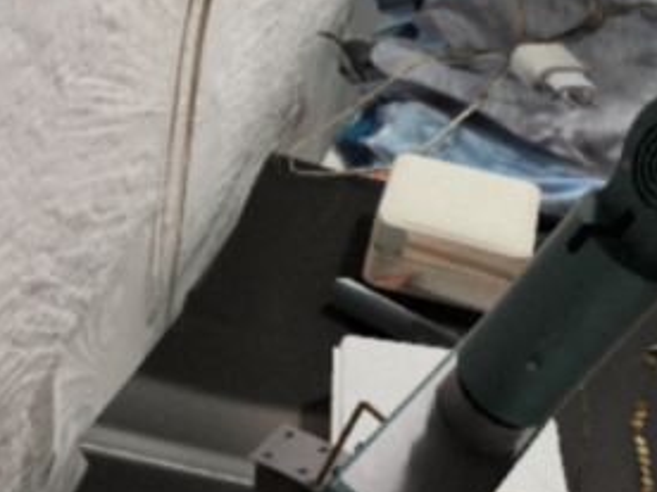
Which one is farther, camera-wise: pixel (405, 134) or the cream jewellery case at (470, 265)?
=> pixel (405, 134)
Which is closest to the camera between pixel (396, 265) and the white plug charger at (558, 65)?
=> pixel (396, 265)
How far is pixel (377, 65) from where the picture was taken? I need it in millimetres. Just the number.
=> 1053
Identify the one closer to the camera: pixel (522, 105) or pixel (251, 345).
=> pixel (251, 345)
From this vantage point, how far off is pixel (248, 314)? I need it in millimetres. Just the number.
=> 835
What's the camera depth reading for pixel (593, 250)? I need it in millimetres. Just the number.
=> 436
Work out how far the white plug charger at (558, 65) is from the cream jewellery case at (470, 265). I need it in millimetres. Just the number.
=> 258
